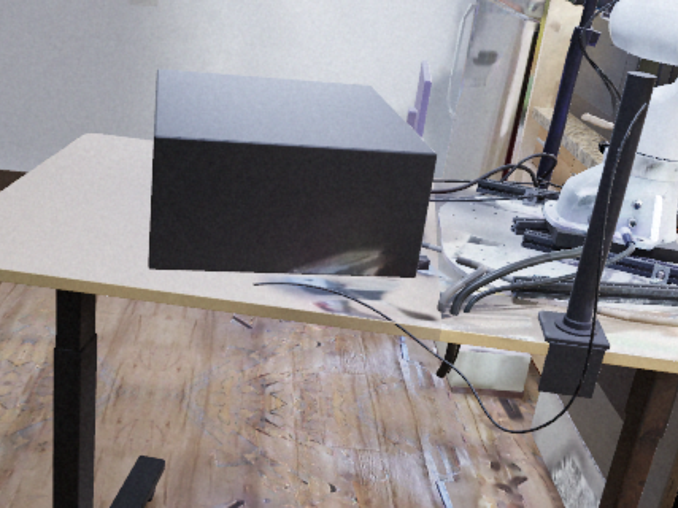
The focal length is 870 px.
Can you tell how far point (475, 240) is from the camera?
Answer: 1.47 m
How much distance separates the camera from point (559, 351)?
Answer: 1.18 m
How far is point (604, 423) from where the picture was taken?
Answer: 2.11 m
